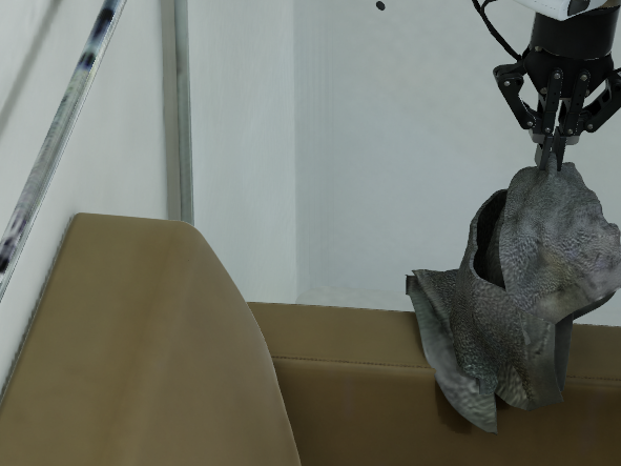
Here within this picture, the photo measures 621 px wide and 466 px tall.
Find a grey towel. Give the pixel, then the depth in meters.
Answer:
(498, 318), 3.171 meters

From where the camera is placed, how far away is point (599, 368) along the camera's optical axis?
127.73 inches

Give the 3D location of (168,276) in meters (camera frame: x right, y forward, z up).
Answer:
(-0.126, 3.098, -0.038)

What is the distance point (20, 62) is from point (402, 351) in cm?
52.8

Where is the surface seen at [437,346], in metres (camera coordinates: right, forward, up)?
(0.119, 3.260, -0.106)

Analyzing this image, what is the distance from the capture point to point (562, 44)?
309.9 centimetres

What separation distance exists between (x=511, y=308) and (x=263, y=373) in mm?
236

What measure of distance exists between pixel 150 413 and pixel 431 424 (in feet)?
1.366

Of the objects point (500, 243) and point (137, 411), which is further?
point (500, 243)

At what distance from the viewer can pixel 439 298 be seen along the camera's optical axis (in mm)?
3309

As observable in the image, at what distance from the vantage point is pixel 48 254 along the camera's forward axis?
311.6 centimetres

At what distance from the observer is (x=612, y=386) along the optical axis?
3.230 meters

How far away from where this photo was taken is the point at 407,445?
3.294 m

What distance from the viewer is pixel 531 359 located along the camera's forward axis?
10.399ft

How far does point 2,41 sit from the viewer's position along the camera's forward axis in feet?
9.433

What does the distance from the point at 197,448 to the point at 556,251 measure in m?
0.389

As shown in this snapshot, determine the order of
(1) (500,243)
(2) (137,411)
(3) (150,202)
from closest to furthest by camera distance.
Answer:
(2) (137,411) < (1) (500,243) < (3) (150,202)
